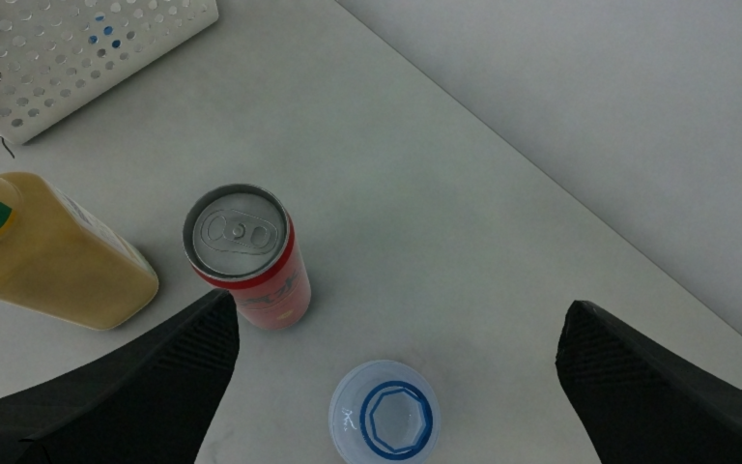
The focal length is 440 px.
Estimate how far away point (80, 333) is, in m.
0.342
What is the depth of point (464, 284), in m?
0.374
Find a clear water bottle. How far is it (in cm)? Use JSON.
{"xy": [405, 404], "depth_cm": 19.9}
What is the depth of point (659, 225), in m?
0.361
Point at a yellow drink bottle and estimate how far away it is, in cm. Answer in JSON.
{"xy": [40, 250], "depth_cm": 23.0}
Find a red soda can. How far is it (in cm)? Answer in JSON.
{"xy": [228, 221], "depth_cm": 22.9}
